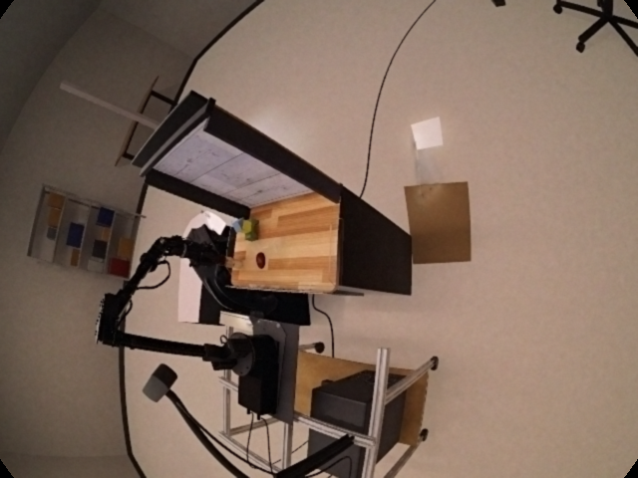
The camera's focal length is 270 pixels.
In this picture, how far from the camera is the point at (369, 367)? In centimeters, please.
83.8 centimetres
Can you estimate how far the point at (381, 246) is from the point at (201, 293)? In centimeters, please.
73.0 centimetres
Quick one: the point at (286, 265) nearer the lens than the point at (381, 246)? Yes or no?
yes
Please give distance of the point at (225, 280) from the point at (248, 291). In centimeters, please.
10.6 centimetres
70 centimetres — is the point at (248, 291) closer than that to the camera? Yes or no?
no
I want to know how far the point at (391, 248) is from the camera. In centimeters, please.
84.4 centimetres
